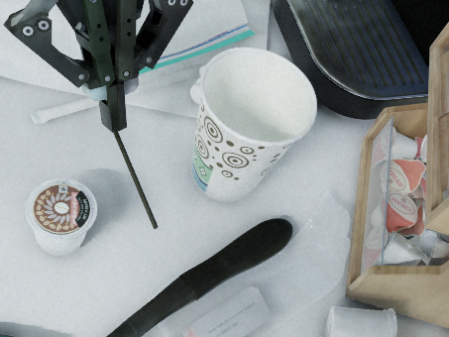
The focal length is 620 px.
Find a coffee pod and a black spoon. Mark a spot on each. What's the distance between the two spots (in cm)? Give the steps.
Coffee pod: pixel (49, 206), depth ≈ 44.2 cm
Black spoon: pixel (178, 290), depth ≈ 44.2 cm
Offset across the image ≈ 11.0 cm
Depth offset = 44.2 − 44.2 = 0.0 cm
Distance = √(offset across the image² + depth offset²) = √(11.0² + 0.0²) = 11.0 cm
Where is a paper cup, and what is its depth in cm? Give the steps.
Position in the image: (244, 88)
Edges: (248, 194), (263, 49)
Size in pixels = √((263 − 248)² + (194 − 49)²) = 146 px
True size ≈ 12.0 cm
Depth = focal length × true size / size in pixels = 620 × 12.0 / 146 = 51.0 cm
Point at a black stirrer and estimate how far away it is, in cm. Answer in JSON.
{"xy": [136, 183], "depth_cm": 44.9}
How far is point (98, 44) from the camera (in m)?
0.404
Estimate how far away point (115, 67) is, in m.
0.428
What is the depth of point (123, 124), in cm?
45.0
